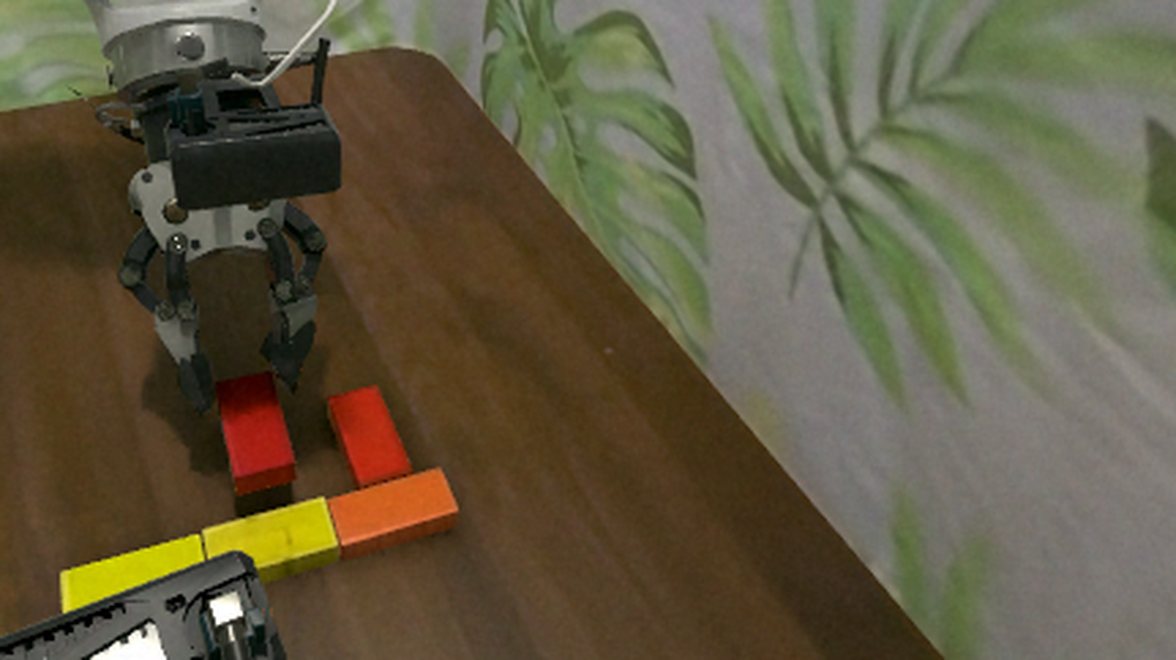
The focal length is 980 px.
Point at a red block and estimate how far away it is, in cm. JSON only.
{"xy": [260, 429], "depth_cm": 47.1}
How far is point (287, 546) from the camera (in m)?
0.461
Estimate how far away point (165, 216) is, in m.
0.473
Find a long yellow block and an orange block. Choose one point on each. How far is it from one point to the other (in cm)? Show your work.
Long yellow block: pixel (315, 541), depth ≈ 46.4 cm
Orange block: pixel (418, 497), depth ≈ 48.8 cm
Difference across the image ≈ 4.9 cm
Depth difference = 48.8 - 46.4 = 2.4 cm
Distance = √(difference across the image² + depth difference²) = √(4.9² + 2.4²) = 5.5 cm
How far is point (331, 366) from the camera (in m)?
0.568
